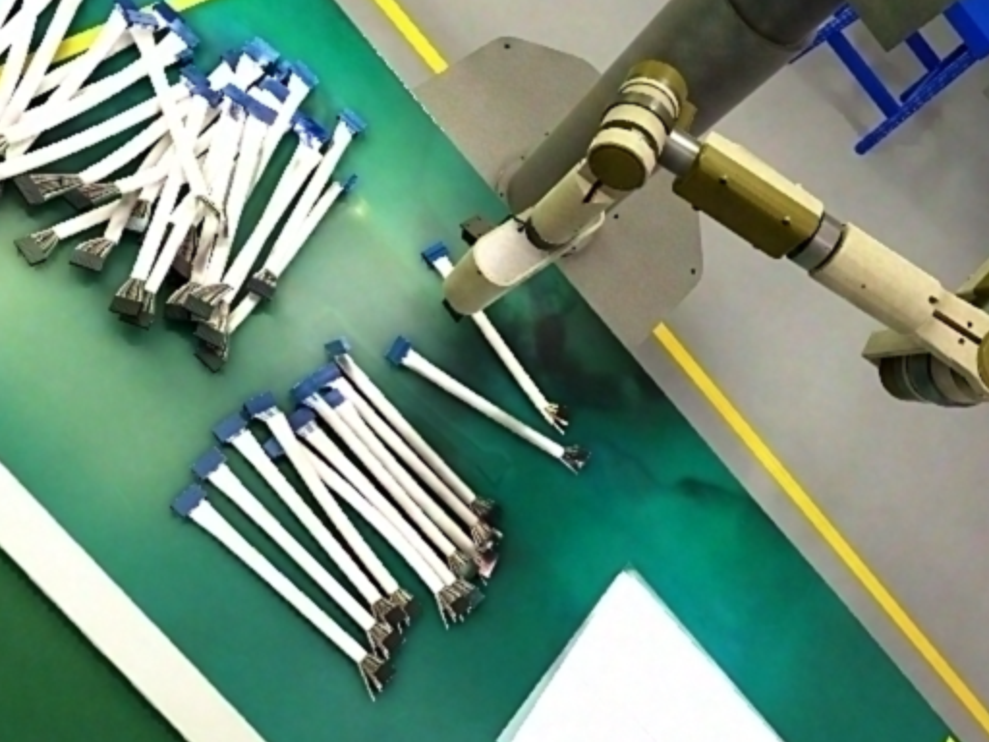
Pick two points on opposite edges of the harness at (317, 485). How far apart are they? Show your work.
Actual span ≈ 24.9 cm
Opposite edges: (256, 398), (411, 619)
Span in pixels = √((411 - 256)² + (619 - 398)²) = 270 px
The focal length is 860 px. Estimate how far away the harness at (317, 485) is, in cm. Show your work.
Depth = focal length × actual span / span in pixels = 860 × 24.9 / 270 = 79.3 cm
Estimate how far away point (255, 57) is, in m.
0.87
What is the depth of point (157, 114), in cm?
82.9
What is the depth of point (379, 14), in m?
1.89
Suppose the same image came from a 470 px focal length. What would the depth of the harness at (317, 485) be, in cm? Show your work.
Depth = focal length × actual span / span in pixels = 470 × 24.9 / 270 = 43.3 cm
